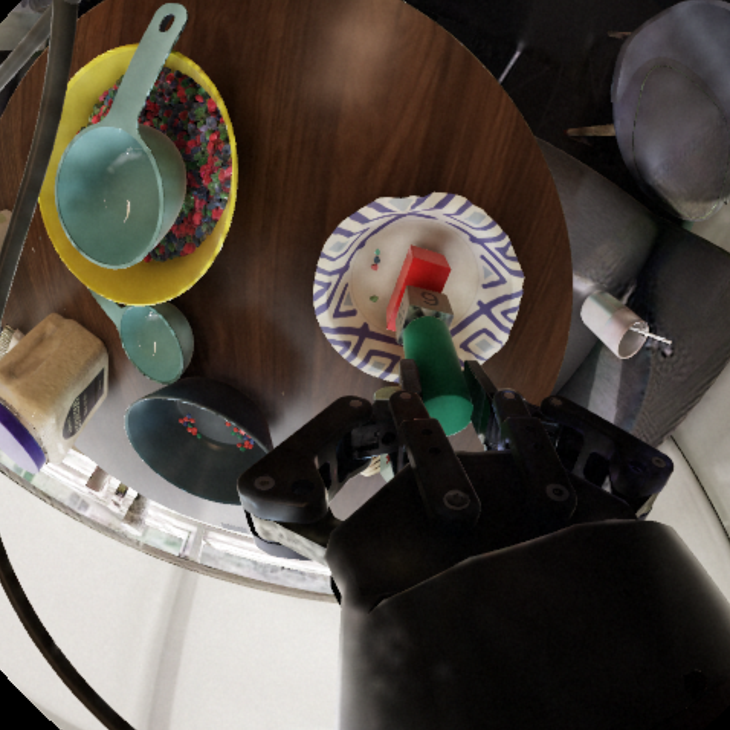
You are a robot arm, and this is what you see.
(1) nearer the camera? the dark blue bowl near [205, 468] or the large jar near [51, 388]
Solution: Closer: the large jar
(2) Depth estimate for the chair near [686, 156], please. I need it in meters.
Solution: Approximately 0.541 meters.
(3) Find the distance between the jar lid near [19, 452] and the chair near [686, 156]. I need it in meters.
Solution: Best guess: 1.471 meters.
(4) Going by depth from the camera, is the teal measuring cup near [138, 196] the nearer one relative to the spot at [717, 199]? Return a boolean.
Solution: true
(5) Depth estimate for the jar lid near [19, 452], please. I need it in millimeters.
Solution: I'd estimate 208 millimeters.
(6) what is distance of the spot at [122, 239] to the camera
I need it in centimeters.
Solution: That's 18.5 centimeters.
